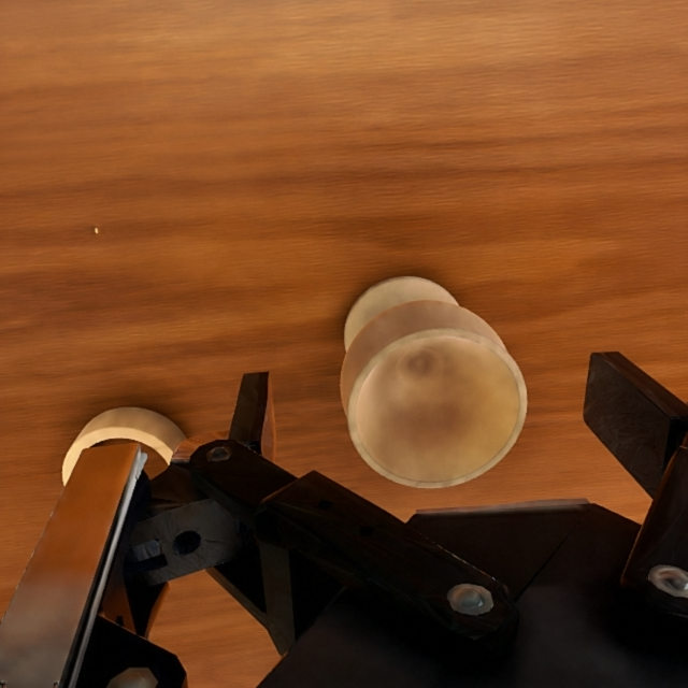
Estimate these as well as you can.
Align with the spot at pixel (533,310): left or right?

Right.

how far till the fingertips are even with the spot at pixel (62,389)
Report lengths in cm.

That'd be 3.6 cm.

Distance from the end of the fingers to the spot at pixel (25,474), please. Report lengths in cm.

It's 15.1 cm.

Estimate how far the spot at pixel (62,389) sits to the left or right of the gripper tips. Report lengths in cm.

Around 11.8 cm left.

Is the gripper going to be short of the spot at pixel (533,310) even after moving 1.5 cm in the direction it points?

Yes

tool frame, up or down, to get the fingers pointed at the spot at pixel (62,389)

In the end effector's frame, pointing straight at the spot at pixel (62,389) requires the gripper to move down.

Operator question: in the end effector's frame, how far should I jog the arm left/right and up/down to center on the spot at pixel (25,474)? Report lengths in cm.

It's 13.7 cm left and 5.3 cm down in the gripper's frame.

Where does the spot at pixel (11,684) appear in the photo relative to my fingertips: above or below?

The spot at pixel (11,684) appears below the fingertips in the photo.

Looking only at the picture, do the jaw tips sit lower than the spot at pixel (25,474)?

No.

